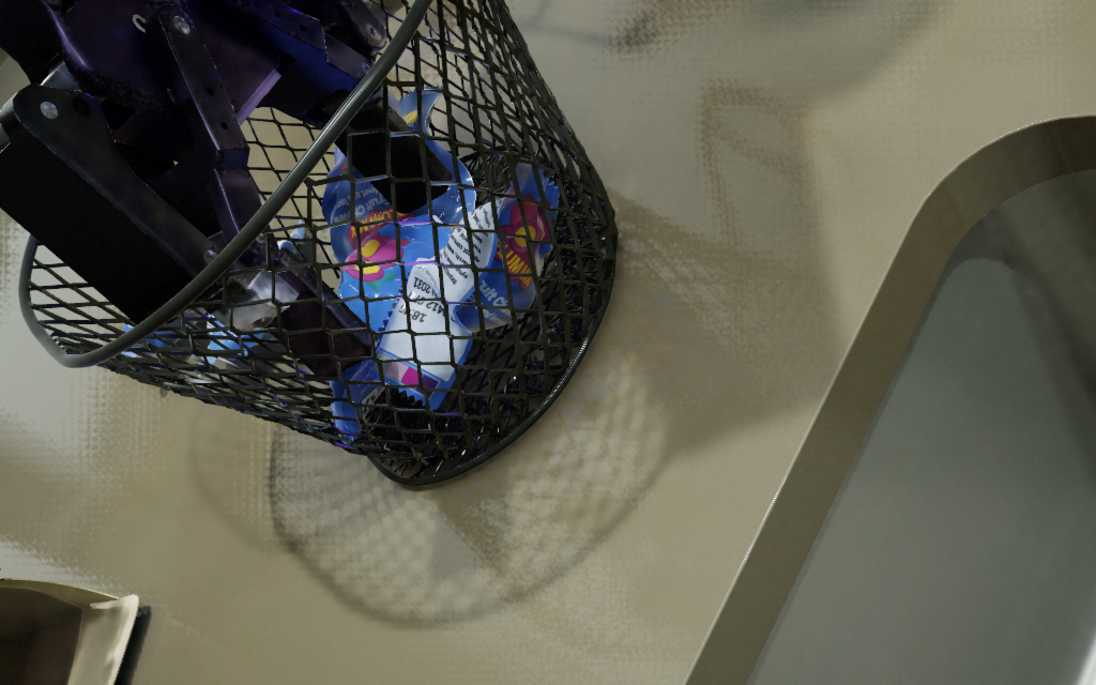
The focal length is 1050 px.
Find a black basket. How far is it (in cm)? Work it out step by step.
Pixel: (72, 355)
Endpoints: (187, 397), (573, 130)
Size in pixels = √((573 - 187)² + (397 - 130)²) = 469 px
Real size ≈ 12.7 cm
Distance from the camera = focal length × real size / size in pixels = 1050 × 12.7 / 469 = 28.4 cm
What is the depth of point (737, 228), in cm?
29.2
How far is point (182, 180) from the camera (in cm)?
26.6
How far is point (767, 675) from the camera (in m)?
0.251
